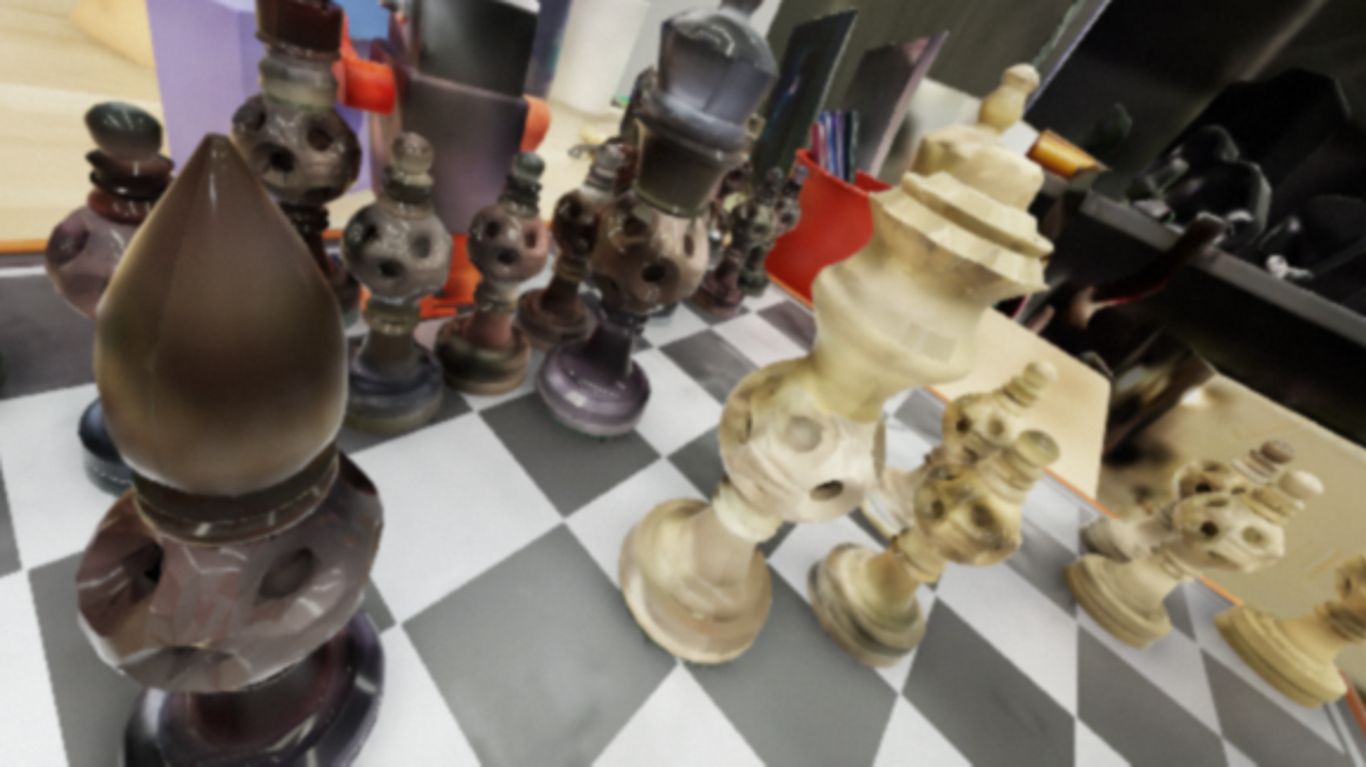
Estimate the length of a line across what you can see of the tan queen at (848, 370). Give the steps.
Real size: about 10.4 cm
Edge pixels: (636, 626), (1026, 158)
Size in pixels = sqrt((1026 - 636)^2 + (626 - 158)^2) = 609 px
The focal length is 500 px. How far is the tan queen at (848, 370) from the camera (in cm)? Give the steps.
Distance from the camera = focal length * real size / size in pixels = 500 * 10.4 / 609 = 8.5 cm
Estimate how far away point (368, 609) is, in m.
0.092
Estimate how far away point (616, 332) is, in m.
0.138
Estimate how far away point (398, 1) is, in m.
0.121
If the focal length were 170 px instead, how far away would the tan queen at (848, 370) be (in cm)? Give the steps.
Distance from the camera = focal length * real size / size in pixels = 170 * 10.4 / 609 = 2.9 cm
